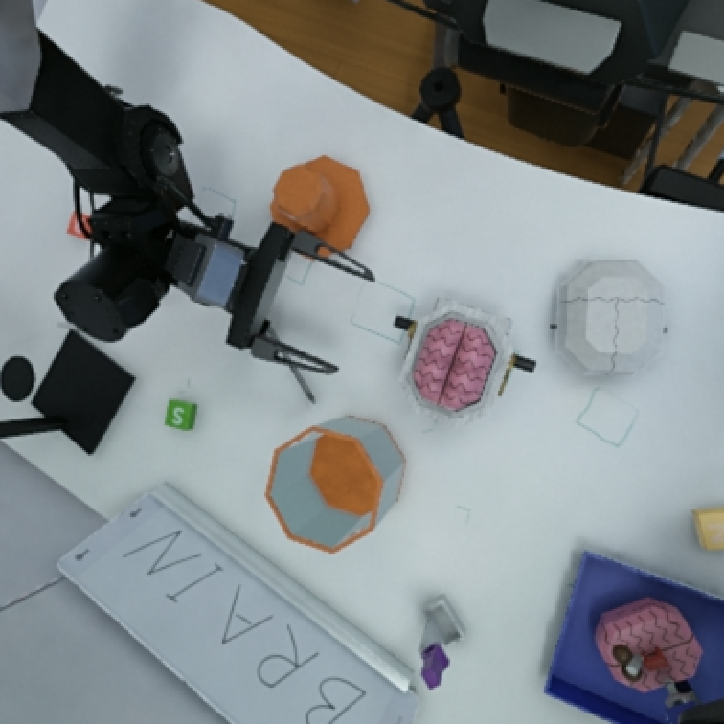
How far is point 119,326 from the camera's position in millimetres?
375

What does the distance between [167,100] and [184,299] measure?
0.787ft

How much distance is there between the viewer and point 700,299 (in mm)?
458

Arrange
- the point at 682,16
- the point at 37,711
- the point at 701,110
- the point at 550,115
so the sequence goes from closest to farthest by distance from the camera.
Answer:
the point at 37,711 < the point at 682,16 < the point at 550,115 < the point at 701,110

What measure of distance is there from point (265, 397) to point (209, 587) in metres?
0.196

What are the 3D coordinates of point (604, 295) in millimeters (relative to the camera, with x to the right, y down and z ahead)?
(197, -55, 431)

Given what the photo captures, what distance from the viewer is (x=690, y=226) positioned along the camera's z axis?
46.0 cm

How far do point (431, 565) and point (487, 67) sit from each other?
55.3cm

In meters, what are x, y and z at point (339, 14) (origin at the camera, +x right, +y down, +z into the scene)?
(-0.054, -0.838, 1.225)

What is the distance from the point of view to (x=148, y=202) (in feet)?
1.287

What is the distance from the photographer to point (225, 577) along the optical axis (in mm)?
536

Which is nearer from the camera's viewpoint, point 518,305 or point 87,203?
point 518,305

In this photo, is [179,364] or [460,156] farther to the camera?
[179,364]

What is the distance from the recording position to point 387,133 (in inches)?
20.89

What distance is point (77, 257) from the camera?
24.81 inches

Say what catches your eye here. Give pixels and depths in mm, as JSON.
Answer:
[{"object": "jar", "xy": [315, 504], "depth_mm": 513}, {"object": "brain", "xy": [464, 359], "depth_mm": 412}, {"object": "skullcap", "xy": [604, 307], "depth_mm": 431}, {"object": "black stand", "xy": [79, 389], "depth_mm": 615}, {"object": "white board", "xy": [207, 621], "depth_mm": 498}]

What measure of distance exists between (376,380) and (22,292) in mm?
480

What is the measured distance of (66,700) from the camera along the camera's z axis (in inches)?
15.80
